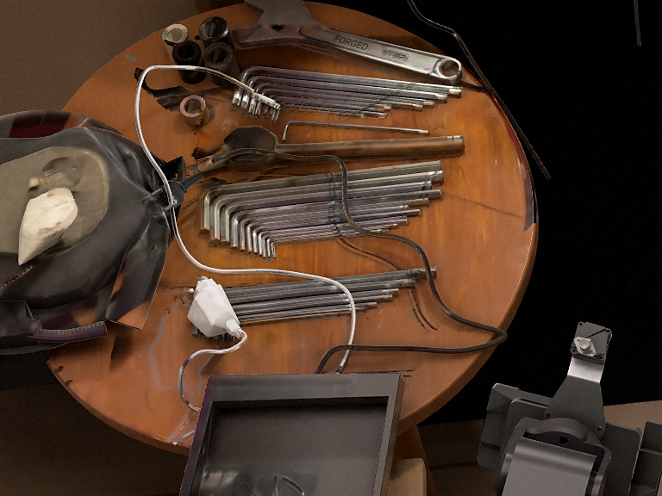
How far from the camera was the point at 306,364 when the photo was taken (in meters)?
2.358

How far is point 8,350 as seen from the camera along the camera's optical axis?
7.802 ft

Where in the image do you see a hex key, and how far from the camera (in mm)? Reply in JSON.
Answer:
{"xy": [271, 79], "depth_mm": 2512}

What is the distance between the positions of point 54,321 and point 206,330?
0.478 ft

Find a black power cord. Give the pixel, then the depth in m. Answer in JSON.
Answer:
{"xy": [358, 348], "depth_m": 2.339}

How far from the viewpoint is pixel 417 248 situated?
2373 millimetres

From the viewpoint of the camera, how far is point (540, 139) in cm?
287.8

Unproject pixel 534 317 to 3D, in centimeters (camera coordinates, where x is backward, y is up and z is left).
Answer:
(-276.8, -7.5, -22.1)

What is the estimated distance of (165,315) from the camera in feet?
7.899

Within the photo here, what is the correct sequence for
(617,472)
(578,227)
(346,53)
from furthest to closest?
1. (578,227)
2. (346,53)
3. (617,472)

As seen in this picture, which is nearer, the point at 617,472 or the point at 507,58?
the point at 617,472

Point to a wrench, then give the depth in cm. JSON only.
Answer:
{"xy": [295, 20], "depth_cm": 253.8}

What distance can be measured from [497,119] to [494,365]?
38.4cm

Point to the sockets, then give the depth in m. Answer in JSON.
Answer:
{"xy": [218, 55], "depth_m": 2.519}

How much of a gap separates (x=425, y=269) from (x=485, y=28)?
2.185 feet

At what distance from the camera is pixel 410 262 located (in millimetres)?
2394

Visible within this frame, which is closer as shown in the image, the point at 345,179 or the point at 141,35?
the point at 345,179

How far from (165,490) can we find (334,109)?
50.2 cm

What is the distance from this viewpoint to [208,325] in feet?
7.707

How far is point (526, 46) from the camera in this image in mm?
2943

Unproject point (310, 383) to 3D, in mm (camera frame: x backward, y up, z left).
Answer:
(-2259, -120, 18)
